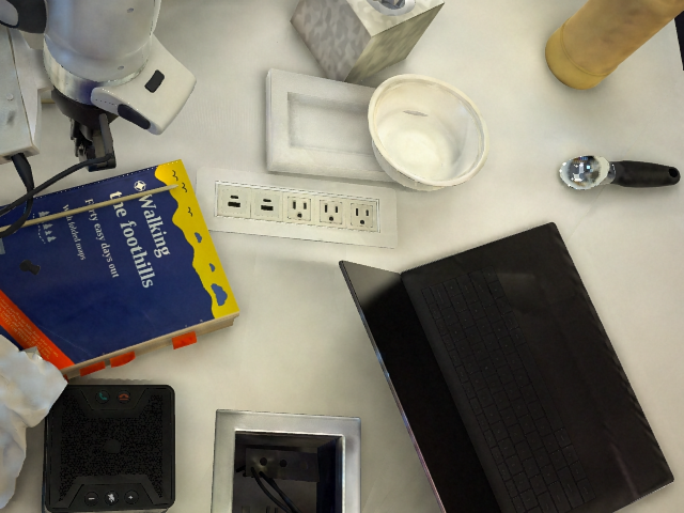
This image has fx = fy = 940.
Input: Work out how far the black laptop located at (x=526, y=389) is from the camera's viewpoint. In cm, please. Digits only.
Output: 109.2
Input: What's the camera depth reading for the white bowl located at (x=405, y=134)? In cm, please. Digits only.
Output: 114.1
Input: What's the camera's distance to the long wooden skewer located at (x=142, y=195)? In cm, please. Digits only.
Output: 99.2
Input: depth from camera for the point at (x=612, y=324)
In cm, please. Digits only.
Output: 117.4
